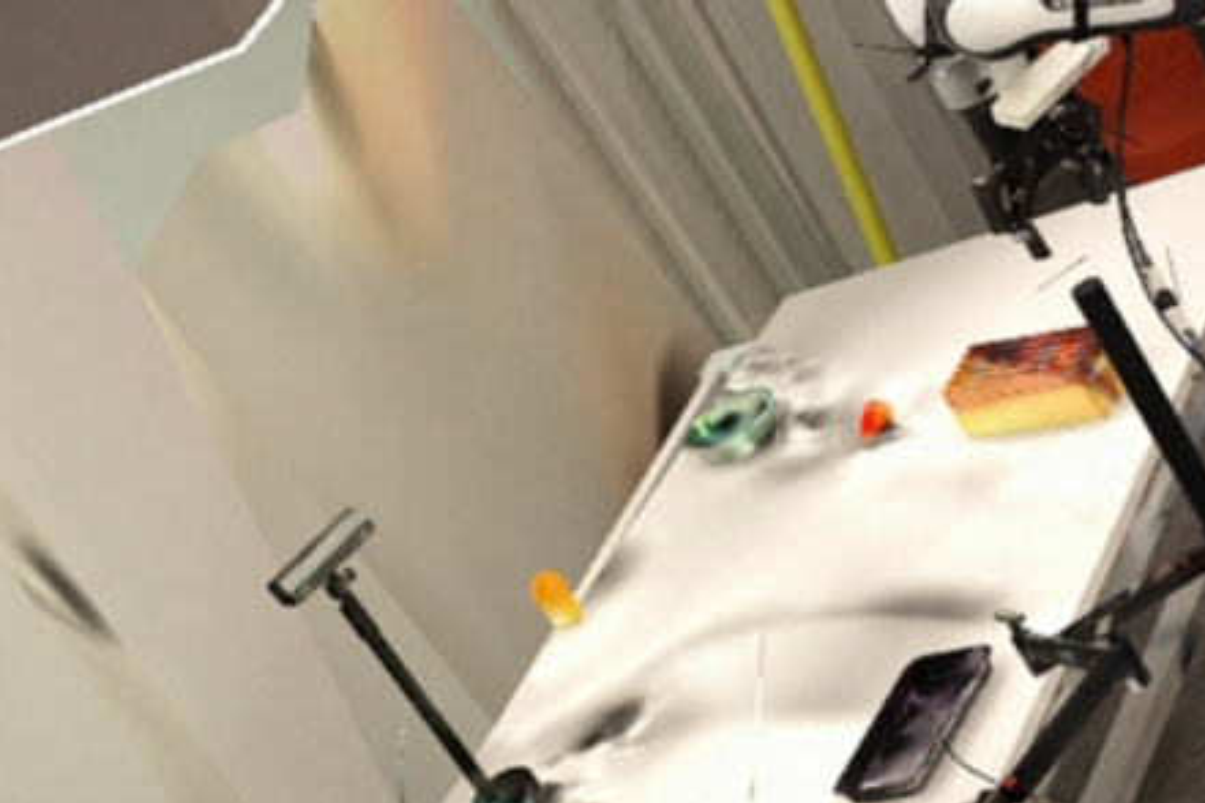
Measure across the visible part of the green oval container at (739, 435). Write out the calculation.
Actual span ≈ 12.0 cm
Edge pixels: (696, 453), (773, 402)
Span in the image = √((773 - 696)² + (453 - 402)²) = 92 px
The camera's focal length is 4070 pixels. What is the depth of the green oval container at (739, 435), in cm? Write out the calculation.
Distance from the camera = focal length · actual span / span in the image = 4070 · 12.0 / 92 = 530.9 cm
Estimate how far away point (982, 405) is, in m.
4.93
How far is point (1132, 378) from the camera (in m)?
4.00
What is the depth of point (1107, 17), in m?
3.67
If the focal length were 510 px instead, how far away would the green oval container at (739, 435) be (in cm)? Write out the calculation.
Distance from the camera = focal length · actual span / span in the image = 510 · 12.0 / 92 = 66.5 cm
